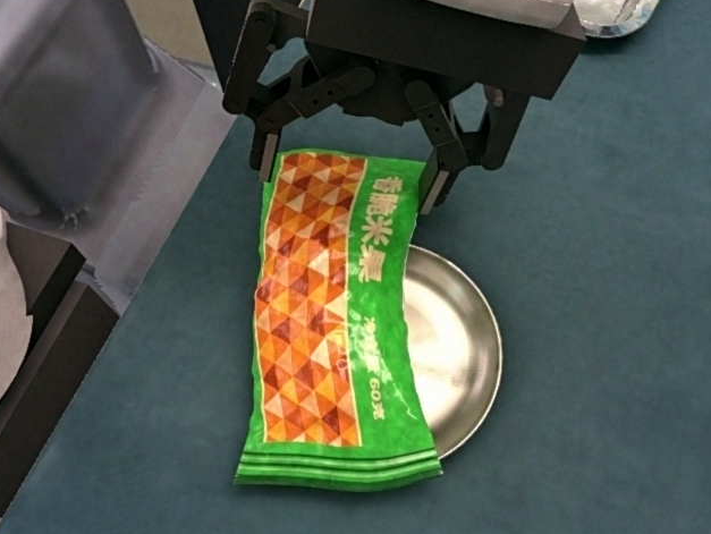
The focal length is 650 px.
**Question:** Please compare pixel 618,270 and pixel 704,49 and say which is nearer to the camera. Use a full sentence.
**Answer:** Pixel 618,270 and pixel 704,49 differ in depth, and the closer of them is pixel 618,270.

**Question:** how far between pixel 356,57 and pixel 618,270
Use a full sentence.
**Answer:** As the crow flies, pixel 356,57 to pixel 618,270 is 212 millimeters.

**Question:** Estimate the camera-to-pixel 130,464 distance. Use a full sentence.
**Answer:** The distance between the lens and pixel 130,464 is 357 millimeters.

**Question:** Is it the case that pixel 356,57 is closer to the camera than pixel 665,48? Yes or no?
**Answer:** yes

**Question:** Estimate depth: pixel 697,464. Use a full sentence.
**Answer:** Looking through the camera, pixel 697,464 is about 346 millimeters away.

